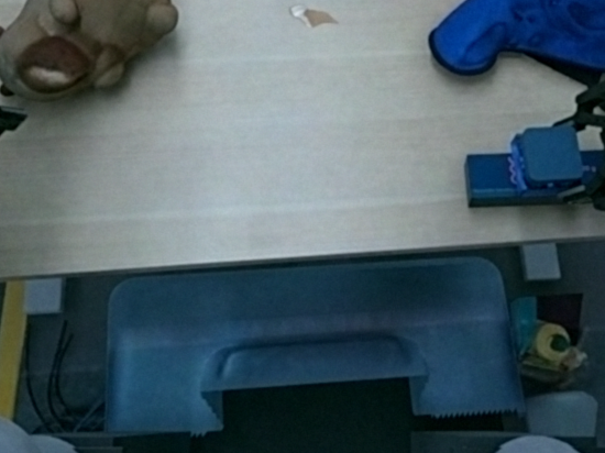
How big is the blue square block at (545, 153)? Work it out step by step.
Actual span ~ 7.5 cm
Edges: (541, 126), (552, 195)
Span in the image = sqrt((552 - 541)**2 + (195 - 126)**2) = 70 px
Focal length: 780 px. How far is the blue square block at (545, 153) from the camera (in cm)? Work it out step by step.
Depth = focal length * actual span / span in the image = 780 * 7.5 / 70 = 83.6 cm
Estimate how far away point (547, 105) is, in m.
0.955
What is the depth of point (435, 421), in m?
1.433
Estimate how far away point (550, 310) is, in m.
1.538
